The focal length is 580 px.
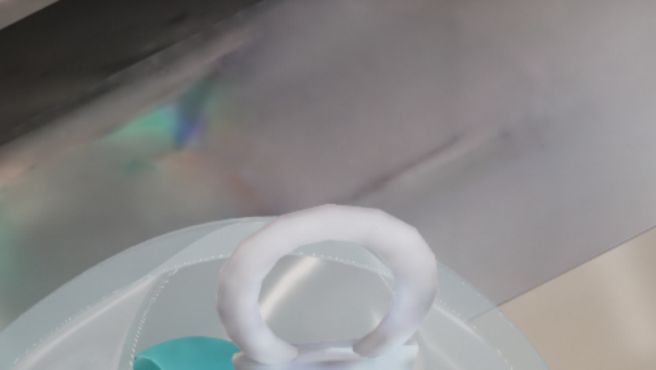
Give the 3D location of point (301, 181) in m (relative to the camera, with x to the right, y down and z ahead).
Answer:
(-0.013, -0.002, 0.274)

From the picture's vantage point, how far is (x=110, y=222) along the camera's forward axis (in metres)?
0.269

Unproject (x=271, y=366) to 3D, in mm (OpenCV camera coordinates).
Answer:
(-6, 19, 60)

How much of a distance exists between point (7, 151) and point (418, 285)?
0.265 m

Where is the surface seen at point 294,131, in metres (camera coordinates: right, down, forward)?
(-0.016, -0.025, 0.273)

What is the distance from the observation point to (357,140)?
0.275 meters

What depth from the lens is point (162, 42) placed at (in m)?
0.237

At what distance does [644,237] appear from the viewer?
1074mm

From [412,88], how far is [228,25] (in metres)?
0.091

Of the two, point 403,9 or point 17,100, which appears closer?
point 17,100

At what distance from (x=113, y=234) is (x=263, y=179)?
0.074 m

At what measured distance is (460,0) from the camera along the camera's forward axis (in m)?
0.275

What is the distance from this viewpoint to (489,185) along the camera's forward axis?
0.279 metres

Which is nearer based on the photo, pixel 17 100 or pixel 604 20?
pixel 17 100

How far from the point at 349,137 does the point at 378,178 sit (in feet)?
0.078

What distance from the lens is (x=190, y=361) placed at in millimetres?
206

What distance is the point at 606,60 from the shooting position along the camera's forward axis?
28.0 cm

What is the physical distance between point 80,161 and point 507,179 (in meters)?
0.202

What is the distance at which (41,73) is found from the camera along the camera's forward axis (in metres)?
0.205

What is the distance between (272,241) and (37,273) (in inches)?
10.18

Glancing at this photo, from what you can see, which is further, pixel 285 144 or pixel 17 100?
pixel 285 144
